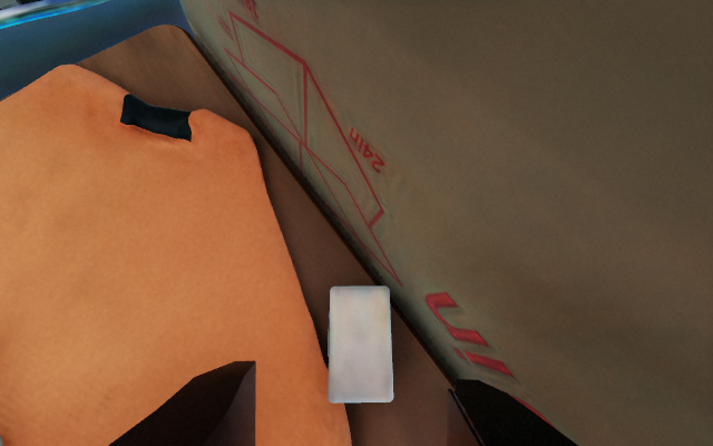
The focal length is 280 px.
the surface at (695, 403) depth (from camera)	1.6 in
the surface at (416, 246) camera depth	3.5 in
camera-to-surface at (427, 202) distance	2.7 in
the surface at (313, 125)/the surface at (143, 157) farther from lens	the surface at (143, 157)
